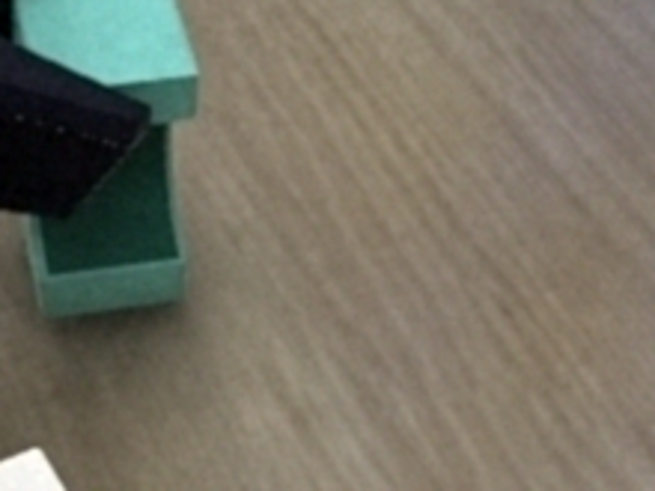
Order pixel (90, 302) and pixel (10, 49) by distance to the camera: which is closest? -> Pixel (10, 49)
Tell me the depth offset from pixel (561, 349) to pixel (462, 43). No need to be exact. -> 0.06 m
What is the distance between the camera and pixel (75, 19)? No need to be exact. -> 0.32 m
